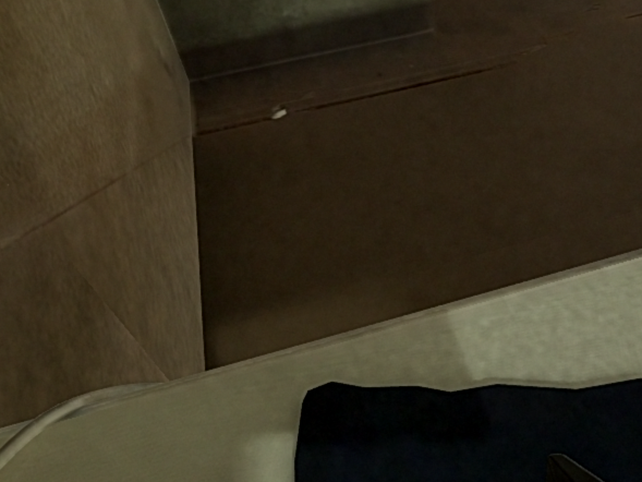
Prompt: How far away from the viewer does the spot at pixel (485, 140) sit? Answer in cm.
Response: 135.0

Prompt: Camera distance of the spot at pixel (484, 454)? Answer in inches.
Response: 5.6

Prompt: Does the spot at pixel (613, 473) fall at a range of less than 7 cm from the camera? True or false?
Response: False.

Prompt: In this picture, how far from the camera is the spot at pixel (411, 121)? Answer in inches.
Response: 56.4

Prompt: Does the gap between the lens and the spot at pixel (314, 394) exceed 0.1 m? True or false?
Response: True.

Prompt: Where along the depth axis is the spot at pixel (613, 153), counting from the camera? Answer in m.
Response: 1.262

